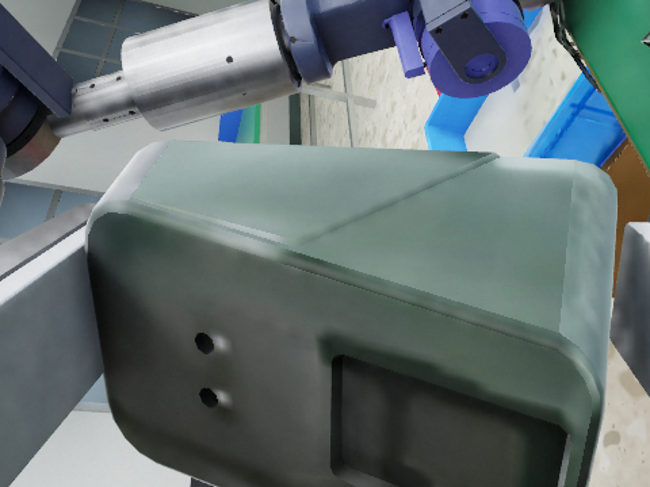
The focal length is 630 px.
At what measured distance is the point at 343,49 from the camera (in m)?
0.506

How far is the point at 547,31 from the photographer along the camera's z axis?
1.127 metres

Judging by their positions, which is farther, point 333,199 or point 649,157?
point 649,157

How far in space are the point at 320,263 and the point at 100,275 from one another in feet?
0.100

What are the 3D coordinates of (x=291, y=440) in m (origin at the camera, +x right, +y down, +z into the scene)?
(-0.004, 0.021, 0.068)

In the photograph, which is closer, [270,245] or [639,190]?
[270,245]

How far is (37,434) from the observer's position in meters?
0.067

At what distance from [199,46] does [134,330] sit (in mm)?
439

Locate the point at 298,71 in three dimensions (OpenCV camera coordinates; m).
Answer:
(-0.021, -0.137, 0.504)

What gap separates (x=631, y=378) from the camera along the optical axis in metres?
1.454

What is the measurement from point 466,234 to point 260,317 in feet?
0.073

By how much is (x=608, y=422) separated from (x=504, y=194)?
164.6 centimetres

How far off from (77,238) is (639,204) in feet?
3.720

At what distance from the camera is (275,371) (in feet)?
0.217

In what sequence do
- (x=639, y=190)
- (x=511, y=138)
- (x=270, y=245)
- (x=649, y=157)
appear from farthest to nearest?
(x=511, y=138)
(x=639, y=190)
(x=649, y=157)
(x=270, y=245)

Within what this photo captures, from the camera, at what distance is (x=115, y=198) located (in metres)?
0.072

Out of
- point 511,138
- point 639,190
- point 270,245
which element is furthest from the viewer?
point 511,138

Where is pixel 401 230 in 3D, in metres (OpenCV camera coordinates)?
(0.008, -0.001, 0.064)

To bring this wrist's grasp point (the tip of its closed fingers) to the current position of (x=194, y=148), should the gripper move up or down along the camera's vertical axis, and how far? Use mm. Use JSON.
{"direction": "up", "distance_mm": 17}

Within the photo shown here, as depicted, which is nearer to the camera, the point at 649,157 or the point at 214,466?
the point at 214,466

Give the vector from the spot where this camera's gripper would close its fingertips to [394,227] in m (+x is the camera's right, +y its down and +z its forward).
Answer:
(0.000, -0.006, -0.024)

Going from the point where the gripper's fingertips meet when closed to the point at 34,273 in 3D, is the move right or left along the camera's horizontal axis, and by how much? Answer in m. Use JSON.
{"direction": "left", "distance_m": 0.036}

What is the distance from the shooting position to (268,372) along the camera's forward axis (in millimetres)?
67

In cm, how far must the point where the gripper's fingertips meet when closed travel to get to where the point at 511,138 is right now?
118.5

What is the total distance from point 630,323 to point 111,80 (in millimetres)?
510

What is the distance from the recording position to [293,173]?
0.247ft

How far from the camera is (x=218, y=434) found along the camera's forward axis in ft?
0.244
